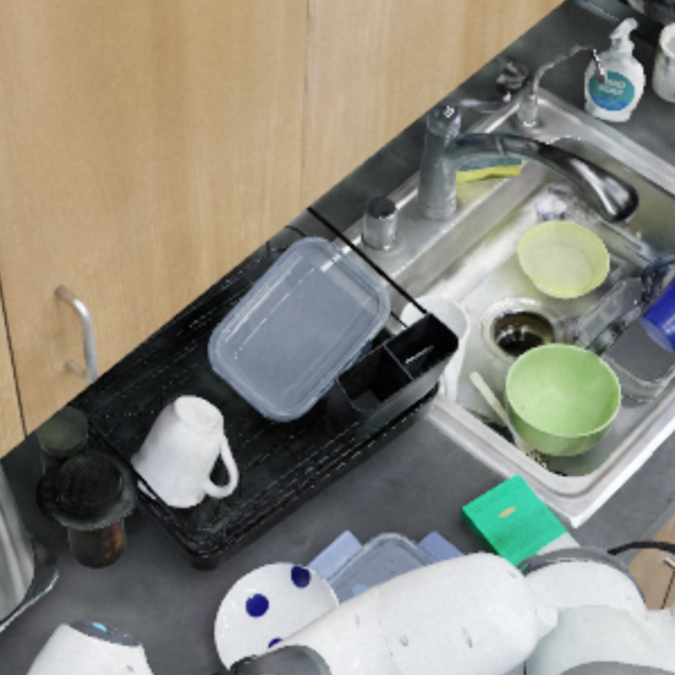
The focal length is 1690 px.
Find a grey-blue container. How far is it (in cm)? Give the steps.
Position in the image: (330, 330)
Endpoints: (241, 395), (360, 264)
Apparent span = sqrt((360 - 241)**2 + (395 - 264)**2) = 177 px
True span ~ 20.5 cm
Depth = focal length * true span / apparent span = 1690 * 20.5 / 177 = 195.7 cm
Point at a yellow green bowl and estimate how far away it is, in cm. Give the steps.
Position in the image: (560, 244)
Endpoints: (532, 228), (593, 288)
Apparent span = sqrt((593 - 532)**2 + (288 - 228)**2) = 86 px
True span ~ 11.8 cm
Depth = focal length * true span / apparent span = 1690 * 11.8 / 86 = 231.9 cm
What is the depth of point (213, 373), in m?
2.057
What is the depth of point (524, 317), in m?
2.318
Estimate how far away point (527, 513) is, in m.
1.910
